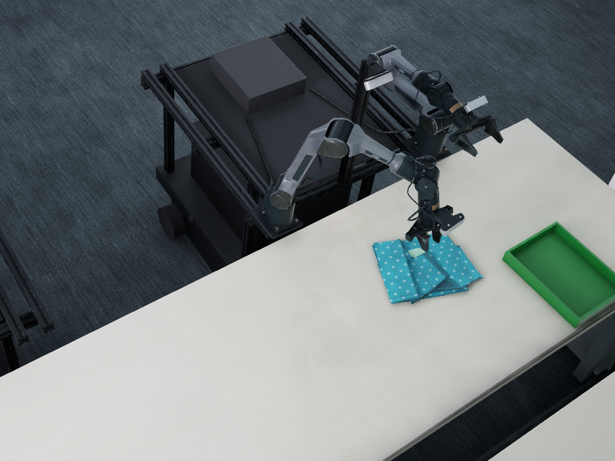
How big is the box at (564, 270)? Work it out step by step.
True span ≈ 29.8 cm
Opposite edges: (528, 237), (604, 308)
Span in the image = √((604 - 528)² + (308 - 237)²) = 104 px
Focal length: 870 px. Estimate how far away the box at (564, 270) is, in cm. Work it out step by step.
Depth = focal length × true span / span in the image = 870 × 29.8 / 104 = 249.3 cm
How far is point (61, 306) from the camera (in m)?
3.27
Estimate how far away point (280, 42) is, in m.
3.18
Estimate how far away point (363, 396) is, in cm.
226.9
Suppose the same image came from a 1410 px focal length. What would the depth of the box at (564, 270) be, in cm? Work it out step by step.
Depth = focal length × true span / span in the image = 1410 × 29.8 / 104 = 404.0 cm
